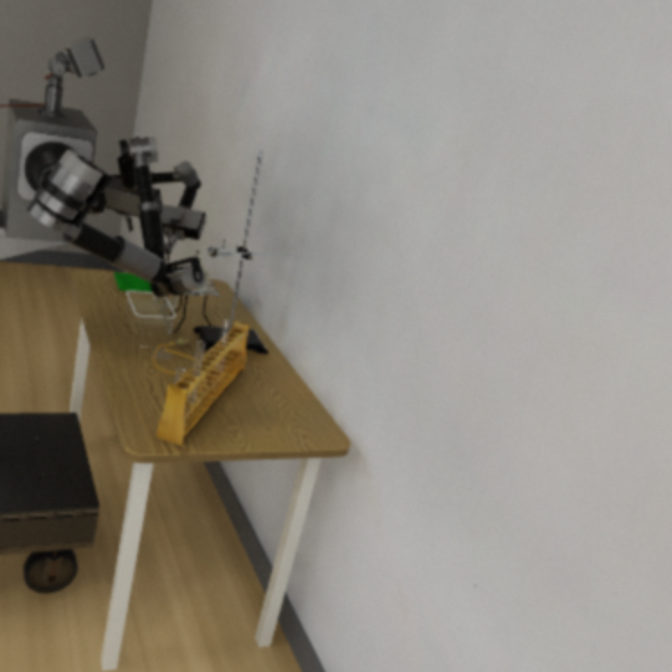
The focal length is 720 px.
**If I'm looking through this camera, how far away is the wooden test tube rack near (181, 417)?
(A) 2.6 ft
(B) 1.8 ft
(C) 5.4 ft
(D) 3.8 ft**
C

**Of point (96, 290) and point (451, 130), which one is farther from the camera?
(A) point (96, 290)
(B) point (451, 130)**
A

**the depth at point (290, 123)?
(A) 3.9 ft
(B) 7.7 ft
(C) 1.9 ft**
B

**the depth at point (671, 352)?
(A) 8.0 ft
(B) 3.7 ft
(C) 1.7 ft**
B

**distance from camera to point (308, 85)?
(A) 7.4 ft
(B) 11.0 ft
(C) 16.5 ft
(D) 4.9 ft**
A

